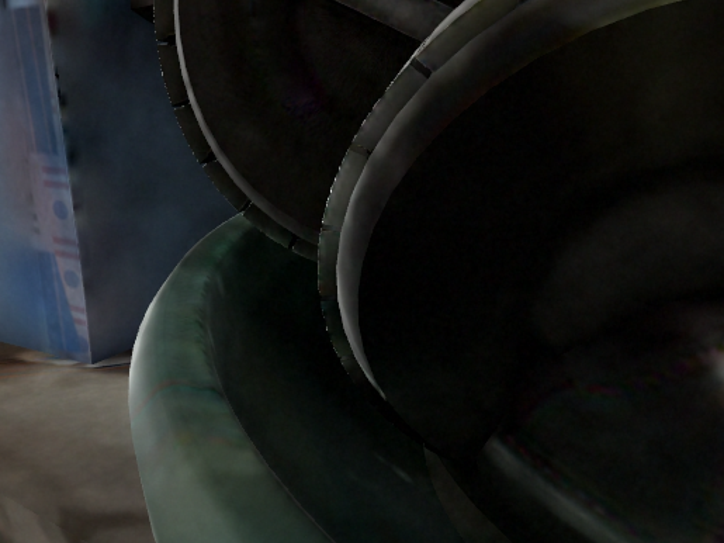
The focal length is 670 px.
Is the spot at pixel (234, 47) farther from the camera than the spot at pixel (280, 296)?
No
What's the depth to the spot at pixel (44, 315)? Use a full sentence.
From the look of it, the spot at pixel (44, 315) is 12.1 inches from the camera.
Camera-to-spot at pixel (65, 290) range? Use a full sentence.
The camera sees the spot at pixel (65, 290) at a depth of 11.6 inches.
